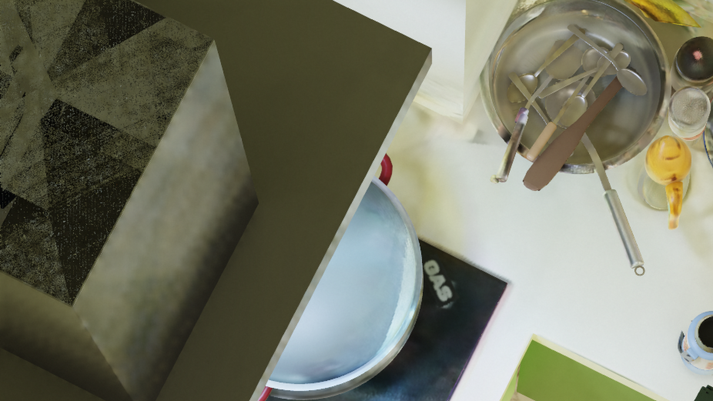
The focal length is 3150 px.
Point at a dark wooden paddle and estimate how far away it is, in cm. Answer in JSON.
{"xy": [554, 152], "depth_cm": 448.9}
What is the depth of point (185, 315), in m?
3.459
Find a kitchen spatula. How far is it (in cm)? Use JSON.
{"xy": [563, 71], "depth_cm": 461.2}
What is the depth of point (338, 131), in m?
3.597
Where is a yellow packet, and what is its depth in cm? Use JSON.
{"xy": [663, 8], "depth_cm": 452.6}
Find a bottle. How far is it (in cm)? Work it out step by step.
Position in the image: (693, 105)
Edges: (668, 111), (709, 111)
Size in the image = 709 − 668 = 41 px
True size ≈ 5.9 cm
Depth = focal length × true size / size in the image = 3150 × 5.9 / 41 = 453.3 cm
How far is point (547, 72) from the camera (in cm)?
460.9
